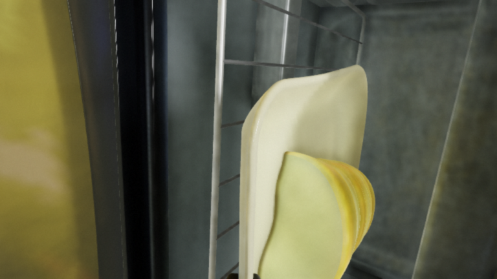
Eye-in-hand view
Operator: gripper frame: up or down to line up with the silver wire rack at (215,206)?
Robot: Move up.
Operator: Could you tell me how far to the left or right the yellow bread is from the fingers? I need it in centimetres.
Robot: Around 3.5 centimetres to the right.
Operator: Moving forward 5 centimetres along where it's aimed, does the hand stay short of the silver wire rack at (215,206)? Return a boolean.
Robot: False
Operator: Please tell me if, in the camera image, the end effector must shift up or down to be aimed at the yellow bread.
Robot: I'd say up.
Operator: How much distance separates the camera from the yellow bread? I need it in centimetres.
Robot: Approximately 9.8 centimetres.
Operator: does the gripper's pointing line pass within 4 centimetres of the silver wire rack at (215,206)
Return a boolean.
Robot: True
